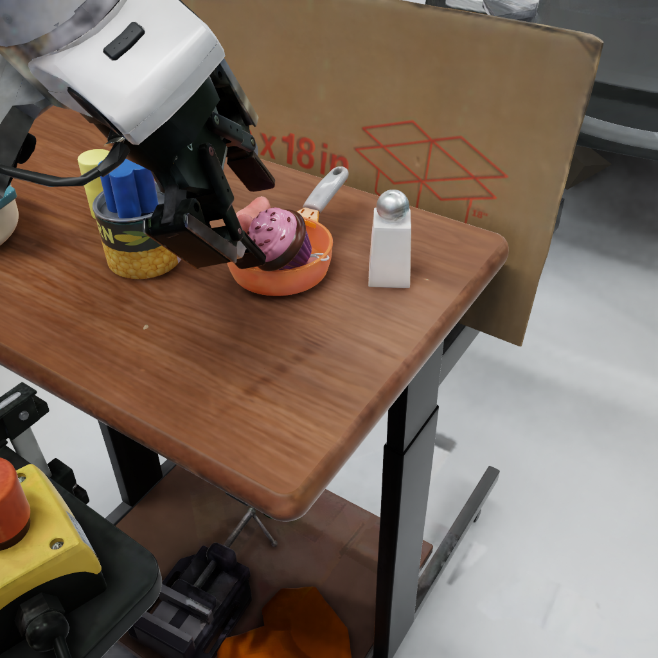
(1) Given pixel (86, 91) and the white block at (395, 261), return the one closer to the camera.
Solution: pixel (86, 91)
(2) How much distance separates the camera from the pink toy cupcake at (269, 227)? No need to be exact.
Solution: about 55 cm
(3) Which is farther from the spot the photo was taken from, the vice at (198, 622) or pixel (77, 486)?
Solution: the vice at (198, 622)
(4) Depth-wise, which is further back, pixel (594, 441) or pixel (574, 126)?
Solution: pixel (594, 441)
